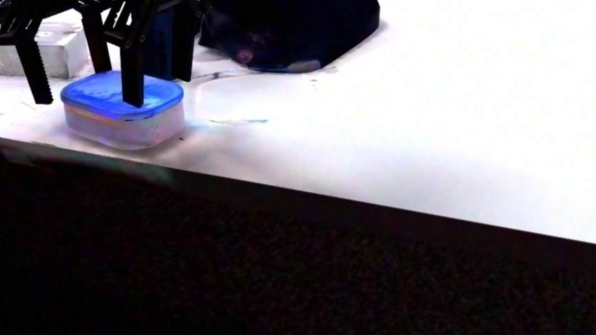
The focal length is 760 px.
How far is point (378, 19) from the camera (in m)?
1.136
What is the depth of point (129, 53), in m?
0.743
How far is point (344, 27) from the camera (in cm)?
105.8
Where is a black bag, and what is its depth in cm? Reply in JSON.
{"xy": [281, 13], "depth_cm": 104.6}
